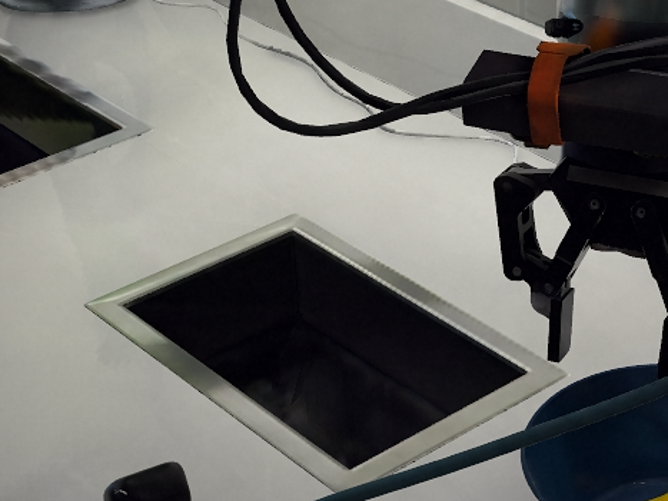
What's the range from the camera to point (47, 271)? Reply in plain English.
The camera depth at point (47, 271) is 127 cm.
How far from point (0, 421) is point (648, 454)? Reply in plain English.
The straight-line distance between point (648, 454) and point (0, 421) is 41 cm.
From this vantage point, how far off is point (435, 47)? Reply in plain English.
In this image, the depth of point (435, 47) is roughly 144 cm.
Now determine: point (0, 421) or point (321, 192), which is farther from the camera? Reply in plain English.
Measured from the camera, the farther of point (0, 421) and point (321, 192) is point (321, 192).
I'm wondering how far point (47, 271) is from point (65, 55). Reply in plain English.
A string stretched from point (65, 55) to point (47, 271) would measure 38 cm.
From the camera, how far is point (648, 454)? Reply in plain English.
Relative to the camera, point (648, 454) sits at a depth of 102 cm.
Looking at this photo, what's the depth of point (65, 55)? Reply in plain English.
The camera depth at point (65, 55) is 160 cm.
